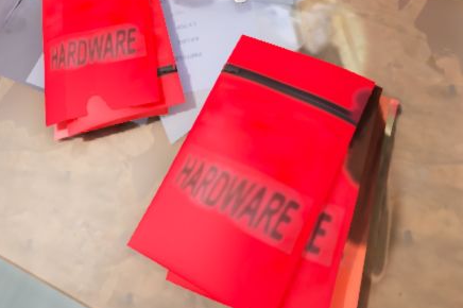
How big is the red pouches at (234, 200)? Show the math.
Physical size ≈ 19.9 cm
Endpoints: (197, 287), (299, 53)
Apparent size = sqrt((299 - 197)^2 + (287 - 53)^2) = 255 px
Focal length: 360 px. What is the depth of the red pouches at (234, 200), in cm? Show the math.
Distance = focal length * physical size / apparent size = 360 * 19.9 / 255 = 28.1 cm
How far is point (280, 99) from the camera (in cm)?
28.5
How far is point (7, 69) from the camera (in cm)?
39.9
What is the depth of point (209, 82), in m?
0.36
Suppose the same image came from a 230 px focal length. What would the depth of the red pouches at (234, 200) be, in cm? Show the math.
Distance = focal length * physical size / apparent size = 230 * 19.9 / 255 = 17.9 cm
